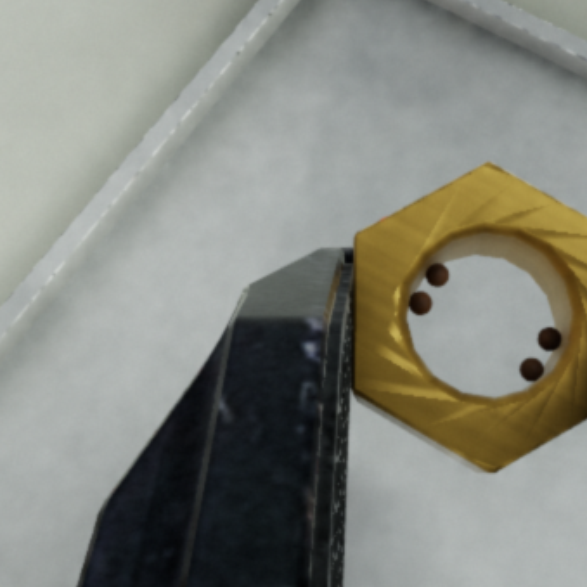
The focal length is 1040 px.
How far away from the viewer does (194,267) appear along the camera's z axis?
185 mm

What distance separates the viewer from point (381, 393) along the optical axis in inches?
3.78

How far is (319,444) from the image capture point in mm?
69

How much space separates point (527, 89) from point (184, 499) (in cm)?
13.8

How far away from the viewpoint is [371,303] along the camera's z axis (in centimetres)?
9.7

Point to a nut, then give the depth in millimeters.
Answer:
(445, 213), 98 millimeters

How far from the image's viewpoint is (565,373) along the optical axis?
0.095m

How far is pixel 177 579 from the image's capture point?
67mm

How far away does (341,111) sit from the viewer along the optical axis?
7.62 inches

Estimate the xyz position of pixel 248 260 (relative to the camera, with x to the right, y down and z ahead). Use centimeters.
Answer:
(-0.8, -0.6, 18.4)

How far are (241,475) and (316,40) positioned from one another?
148 mm

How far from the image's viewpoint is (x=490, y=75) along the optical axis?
19.3 centimetres

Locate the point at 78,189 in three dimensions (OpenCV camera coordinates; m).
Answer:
(-0.040, -0.019, 0.200)
